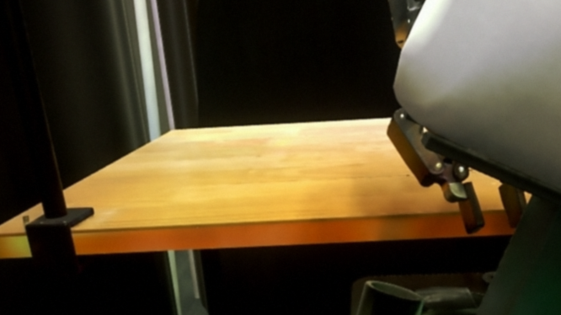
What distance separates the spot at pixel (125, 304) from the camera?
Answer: 0.978 m.
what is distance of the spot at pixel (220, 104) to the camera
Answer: 1.365 m.
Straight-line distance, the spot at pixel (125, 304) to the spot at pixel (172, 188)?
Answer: 0.403 m.
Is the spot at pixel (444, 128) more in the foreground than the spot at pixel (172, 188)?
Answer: Yes.
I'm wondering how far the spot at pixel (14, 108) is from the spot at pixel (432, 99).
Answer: 0.654 m.
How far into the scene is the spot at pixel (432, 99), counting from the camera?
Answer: 0.181 m.
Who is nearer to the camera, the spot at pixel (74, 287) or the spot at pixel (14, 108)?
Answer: The spot at pixel (74, 287).
